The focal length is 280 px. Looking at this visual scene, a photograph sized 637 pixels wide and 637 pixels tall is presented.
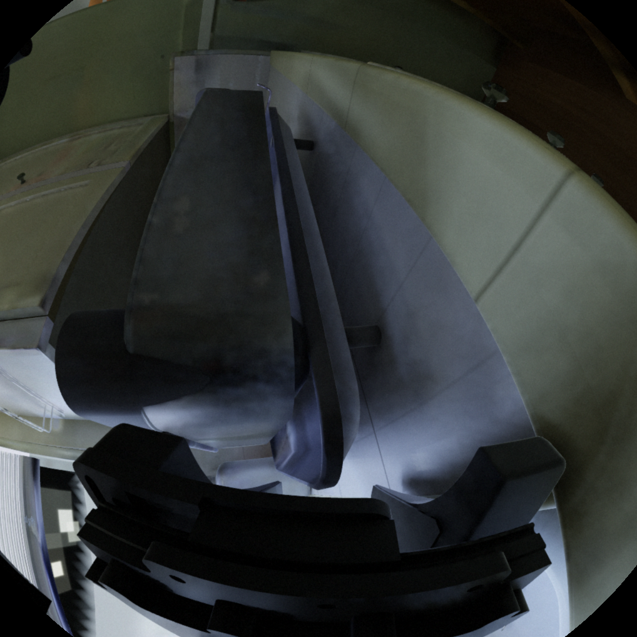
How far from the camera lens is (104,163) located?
452mm

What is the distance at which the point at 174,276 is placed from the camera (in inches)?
4.00

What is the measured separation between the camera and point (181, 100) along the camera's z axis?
0.68m

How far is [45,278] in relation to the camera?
0.24 metres

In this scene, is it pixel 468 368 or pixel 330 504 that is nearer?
pixel 330 504

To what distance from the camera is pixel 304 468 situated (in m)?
0.17

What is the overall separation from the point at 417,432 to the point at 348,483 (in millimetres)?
128

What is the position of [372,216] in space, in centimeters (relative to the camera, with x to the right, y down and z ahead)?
(3.2, -6.0, 15.3)

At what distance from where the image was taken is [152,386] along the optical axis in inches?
3.51

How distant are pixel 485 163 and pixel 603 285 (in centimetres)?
4.9

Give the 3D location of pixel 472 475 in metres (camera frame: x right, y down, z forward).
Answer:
(0.033, 0.033, 0.046)

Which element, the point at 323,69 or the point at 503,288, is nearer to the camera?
the point at 503,288

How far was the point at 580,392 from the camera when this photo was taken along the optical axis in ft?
0.14

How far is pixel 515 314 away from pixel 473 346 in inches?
1.04

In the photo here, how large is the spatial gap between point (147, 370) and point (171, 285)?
34 millimetres

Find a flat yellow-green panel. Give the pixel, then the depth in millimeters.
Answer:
(137,137), 556 millimeters

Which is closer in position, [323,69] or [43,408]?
[323,69]

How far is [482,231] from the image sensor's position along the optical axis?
0.07m
